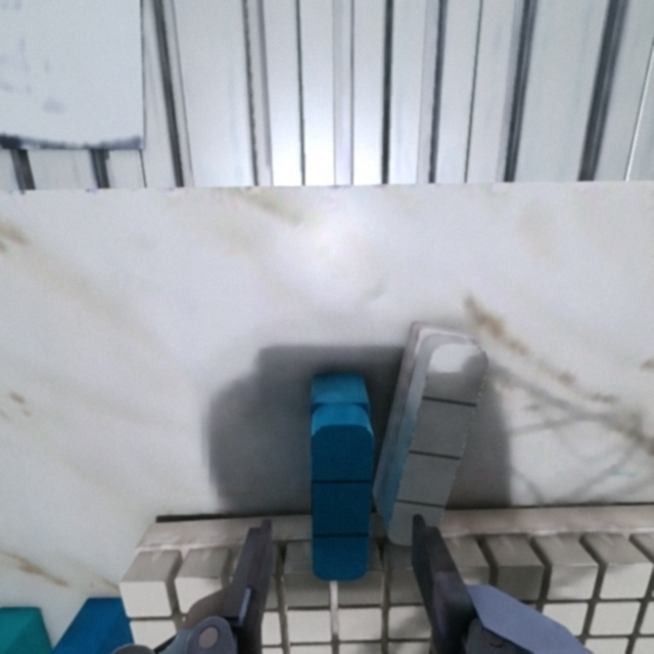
Which is nearest the camera out of the point at <306, 593> and the point at <341, 470>?
Answer: It looks like the point at <341, 470> is nearer.
i need the depth for the white building block at <454, 392>
Answer: The camera is 15.2 centimetres from the white building block at <454, 392>.
From this vantage point, how far off is the point at <500, 10>?
Answer: I'd estimate 15.0 centimetres.
How far back from the lens is the point at <315, 54>?
Answer: The point at <315, 54> sits about 15.4 centimetres away.
Give the depth of the point at <191, 41> relative to the camera.
Answer: Maybe 15.3 centimetres.
Is the point at <468, 550> at less than 8 centimetres from the camera?
Answer: No.
please estimate depth for the point at <646, 56>
Answer: Its depth is about 15.4 centimetres.
How much is the distance from the point at <191, 41> to the white building block at <454, 392>?
Answer: Estimated: 22.4 centimetres.
